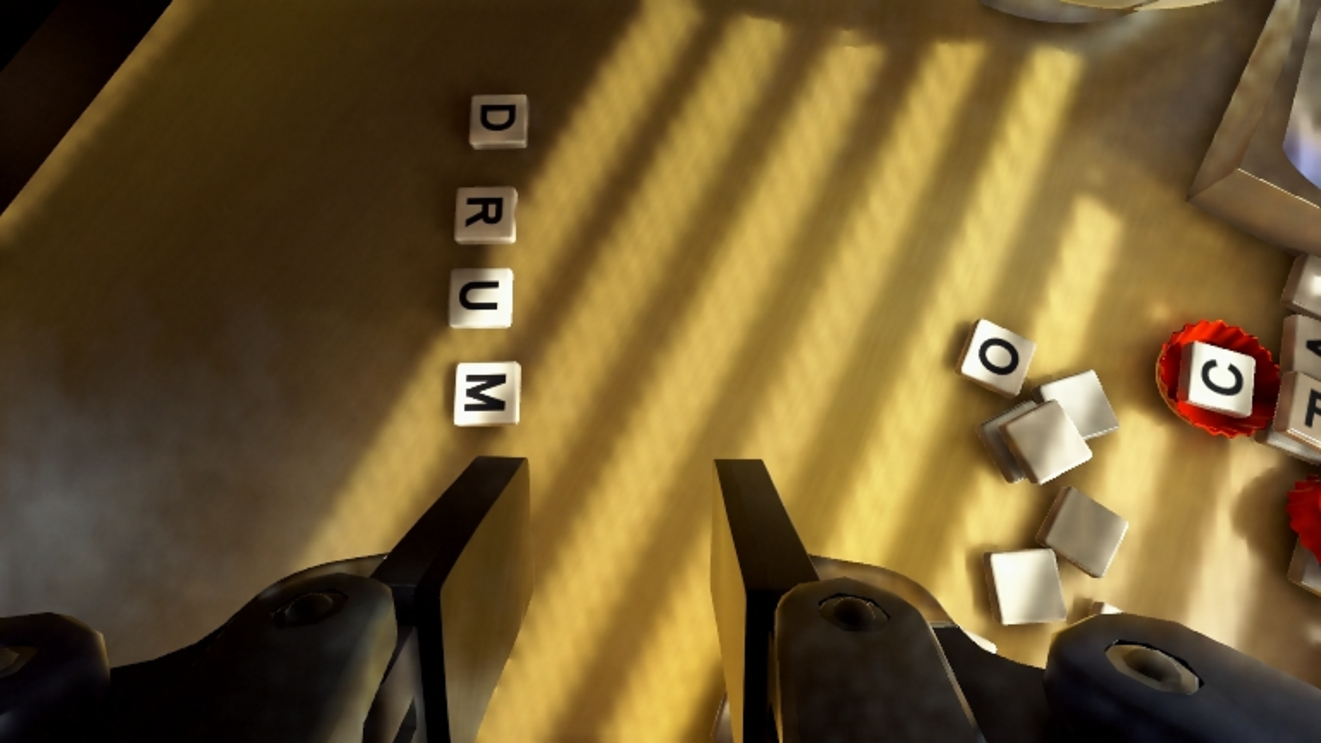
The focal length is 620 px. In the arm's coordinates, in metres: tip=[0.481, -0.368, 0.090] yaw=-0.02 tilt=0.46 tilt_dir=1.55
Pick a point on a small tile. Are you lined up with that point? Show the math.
Small tile: at (1290, 448)
Spot straight below the gripper: (638, 524)
Error right in the picture ≈ 0.187 m
Error up in the picture ≈ 0.022 m
Picture right, in the arm's axes = (cos(yaw), sin(yaw)) = (cos(-0.02), sin(-0.02)) = (1.000, -0.020)
Picture up, in the arm's axes = (-sin(yaw), cos(yaw)) = (0.020, 1.000)
Move = error right · picture right + error up · picture up = 0.187 · (1.000, -0.020) + 0.022 · (0.020, 1.000) = (0.187, 0.018) m
New position = tip + move = (0.481, -0.368) + (0.187, 0.018) = (0.668, -0.350) m
Length of the move = √(0.187² + 0.018²) = 0.188 m
Lined up (within 0.02 m)? 0.188 ≥ 0.02, so no
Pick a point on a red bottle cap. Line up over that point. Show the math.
Red bottle cap: at (1271, 382)
Spot straight below the gripper: (638, 524)
Error right in the picture ≈ 0.184 m
Error up in the picture ≈ 0.041 m
Picture right, in the arm's axes = (cos(yaw), sin(yaw)) = (cos(-0.02), sin(-0.02)) = (1.000, -0.020)
Picture up, in the arm's axes = (-sin(yaw), cos(yaw)) = (0.020, 1.000)
Move = error right · picture right + error up · picture up = 0.184 · (1.000, -0.020) + 0.041 · (0.020, 1.000) = (0.185, 0.037) m
New position = tip + move = (0.481, -0.368) + (0.185, 0.037) = (0.666, -0.331) m
Length of the move = √(0.185² + 0.037²) = 0.189 m
Lined up before moving (within 0.02 m)? 0.189 ≥ 0.02, so no
